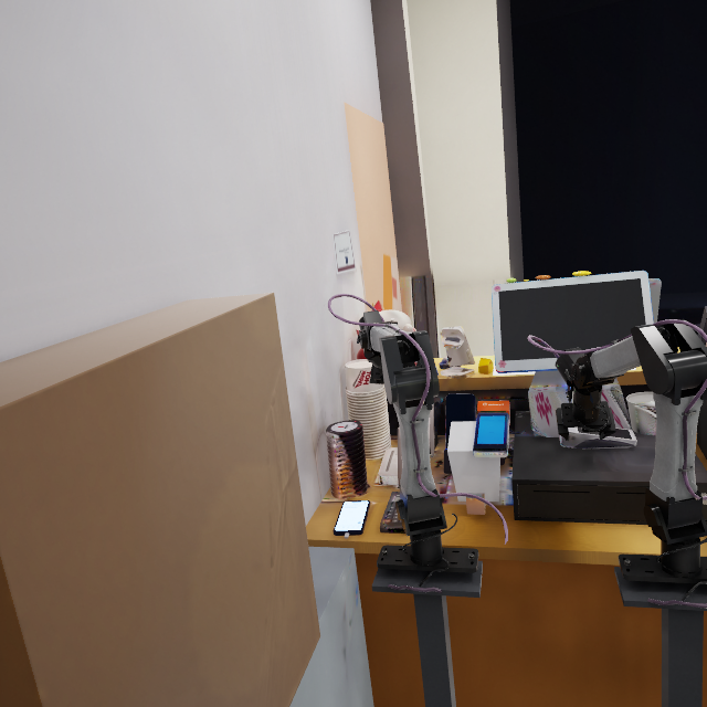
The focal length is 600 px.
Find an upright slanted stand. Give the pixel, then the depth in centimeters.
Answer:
(463, 355), 183.4 centimeters

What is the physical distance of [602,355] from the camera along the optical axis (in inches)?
46.38

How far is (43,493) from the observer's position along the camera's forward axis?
1.586ft

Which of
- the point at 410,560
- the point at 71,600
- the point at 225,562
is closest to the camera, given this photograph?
the point at 71,600

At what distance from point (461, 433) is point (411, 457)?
1.399ft

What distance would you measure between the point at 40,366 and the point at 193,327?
176 millimetres

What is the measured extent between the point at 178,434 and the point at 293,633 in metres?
0.468

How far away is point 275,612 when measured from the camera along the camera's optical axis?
891 millimetres

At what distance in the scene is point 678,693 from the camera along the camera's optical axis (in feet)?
3.603

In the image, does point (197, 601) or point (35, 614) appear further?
point (197, 601)

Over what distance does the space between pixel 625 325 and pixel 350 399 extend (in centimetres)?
78.5

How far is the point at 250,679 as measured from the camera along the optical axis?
0.805 metres

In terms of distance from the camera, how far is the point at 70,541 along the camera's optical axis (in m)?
0.508

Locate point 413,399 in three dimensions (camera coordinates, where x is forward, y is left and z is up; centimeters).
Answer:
(110.5, -11.2, -8.5)

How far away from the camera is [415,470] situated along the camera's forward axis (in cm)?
114.0

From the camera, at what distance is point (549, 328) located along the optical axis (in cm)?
152.3

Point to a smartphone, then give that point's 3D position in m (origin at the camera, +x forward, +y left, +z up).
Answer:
[355, 513], at (1.486, -0.004, -0.398)

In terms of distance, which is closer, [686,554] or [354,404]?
[686,554]

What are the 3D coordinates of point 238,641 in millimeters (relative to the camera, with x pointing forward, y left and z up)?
(776, 150, -374)
